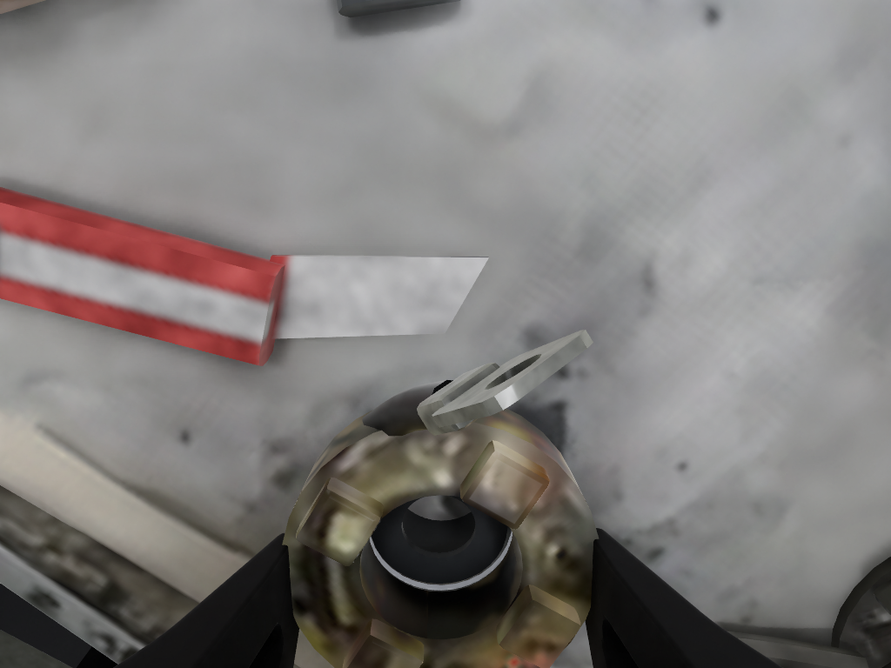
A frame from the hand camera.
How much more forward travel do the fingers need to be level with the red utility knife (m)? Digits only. 0.018
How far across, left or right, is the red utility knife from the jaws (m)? 0.048 to the left
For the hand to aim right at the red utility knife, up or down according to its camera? up
